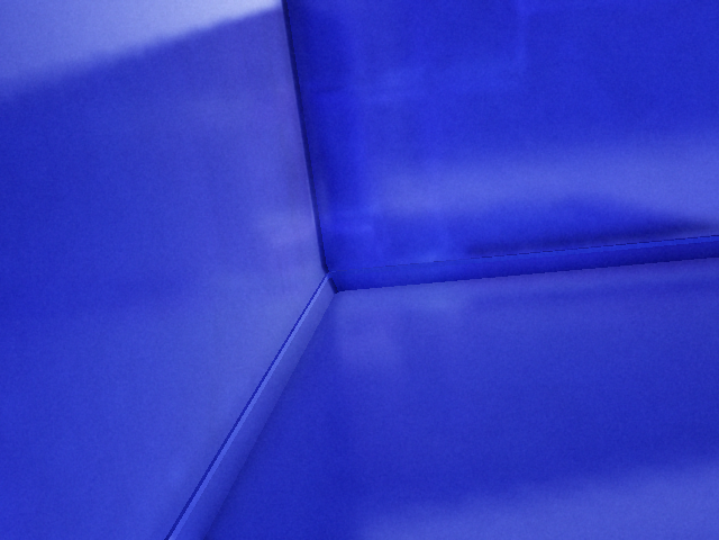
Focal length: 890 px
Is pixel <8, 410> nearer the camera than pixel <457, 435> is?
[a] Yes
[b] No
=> [a] Yes
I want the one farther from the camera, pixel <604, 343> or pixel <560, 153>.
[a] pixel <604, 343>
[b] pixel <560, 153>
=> [b] pixel <560, 153>
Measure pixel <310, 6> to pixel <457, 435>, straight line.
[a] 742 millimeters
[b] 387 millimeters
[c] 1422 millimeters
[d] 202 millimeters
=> [d] 202 millimeters
